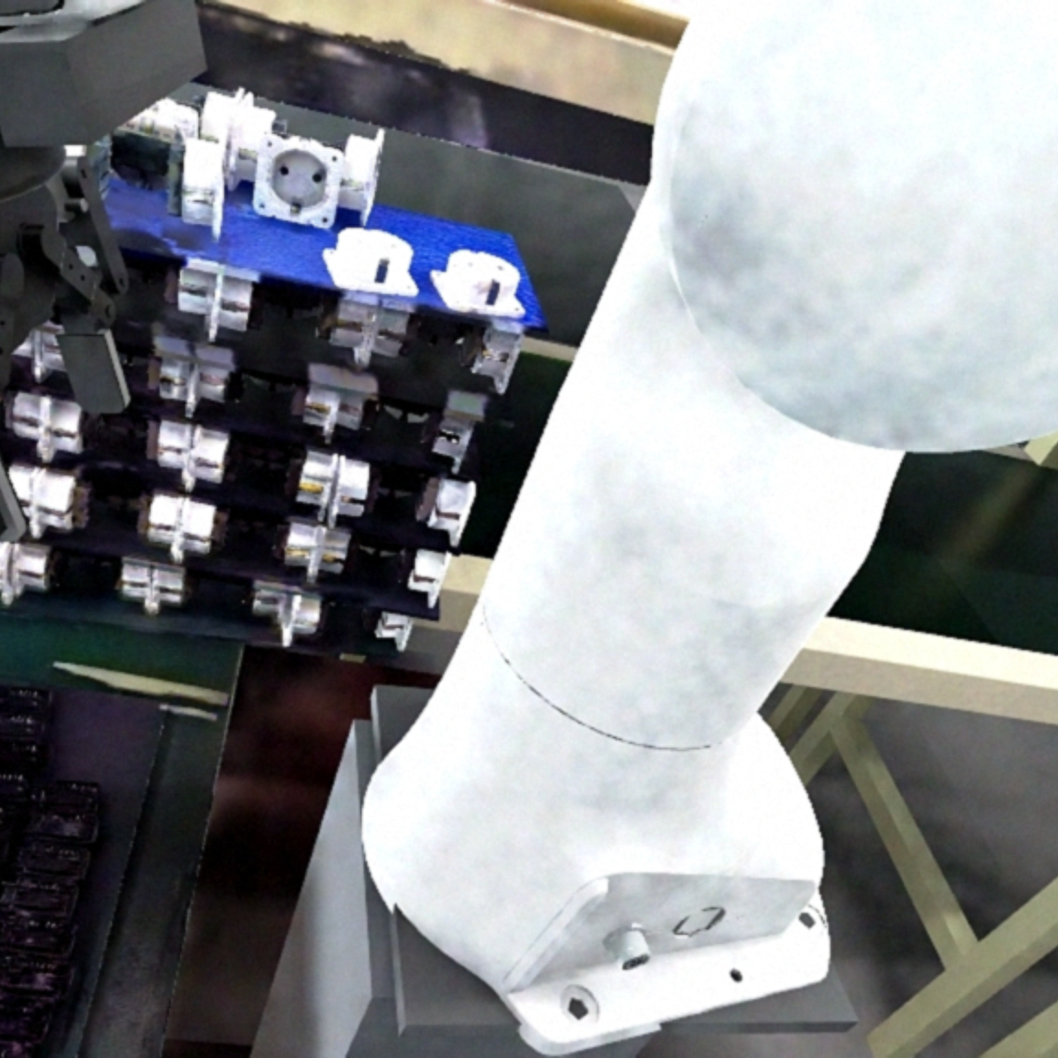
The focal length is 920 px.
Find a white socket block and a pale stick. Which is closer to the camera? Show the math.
White socket block: pixel (491, 272), depth ≈ 51.2 cm
Pale stick: pixel (118, 678), depth ≈ 57.1 cm
Comparison: 51.2 < 57.1
Closer: white socket block
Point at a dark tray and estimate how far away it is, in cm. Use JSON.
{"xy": [89, 737], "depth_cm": 53.2}
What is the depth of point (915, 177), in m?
0.132
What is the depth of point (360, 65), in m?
0.559
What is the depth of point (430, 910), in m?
0.374
